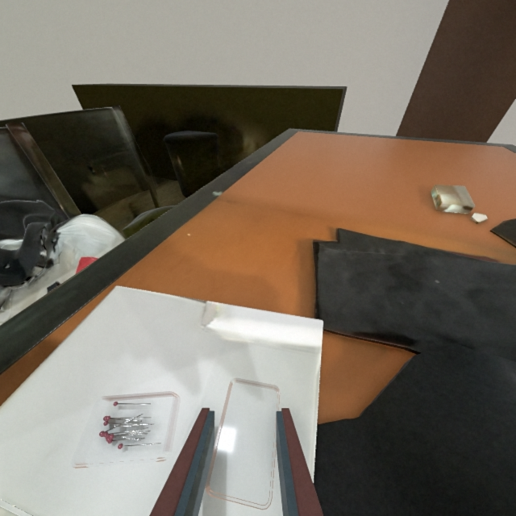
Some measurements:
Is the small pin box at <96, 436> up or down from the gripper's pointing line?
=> It's down in the gripper's frame.
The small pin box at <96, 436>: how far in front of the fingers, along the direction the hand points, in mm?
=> It's 14 millimetres.
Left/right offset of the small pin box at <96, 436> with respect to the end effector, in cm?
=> Looks like 9.1 centimetres to the left.
